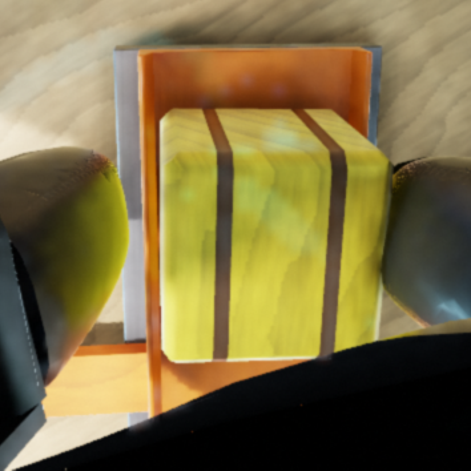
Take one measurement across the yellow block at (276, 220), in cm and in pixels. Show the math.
Actual size ~ 3.6 cm
Edge pixels: (276, 109), (276, 360)
Size in pixels = 360 - 109 = 251 px
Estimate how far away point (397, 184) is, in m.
0.09
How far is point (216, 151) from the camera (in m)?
0.09
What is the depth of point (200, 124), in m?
0.10
